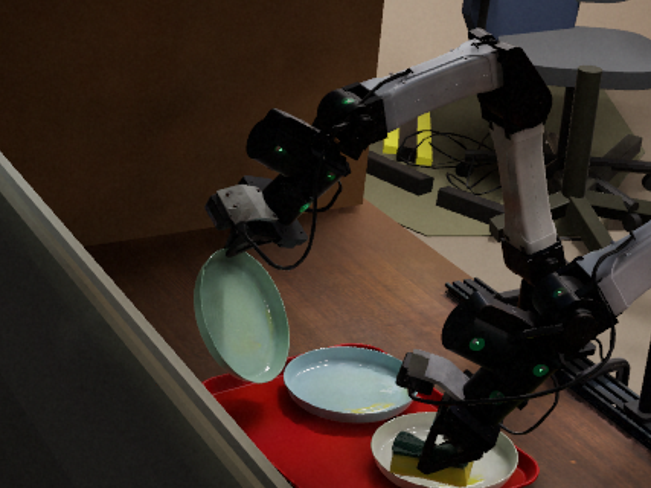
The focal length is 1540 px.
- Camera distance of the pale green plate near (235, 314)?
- approximately 2.04 m
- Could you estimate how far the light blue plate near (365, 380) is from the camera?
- approximately 2.13 m
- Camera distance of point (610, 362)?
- approximately 2.16 m
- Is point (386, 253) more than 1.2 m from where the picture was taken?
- yes
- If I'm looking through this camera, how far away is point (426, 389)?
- approximately 1.72 m
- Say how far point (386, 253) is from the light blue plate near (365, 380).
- approximately 0.45 m
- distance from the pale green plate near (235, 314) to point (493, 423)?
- approximately 0.46 m
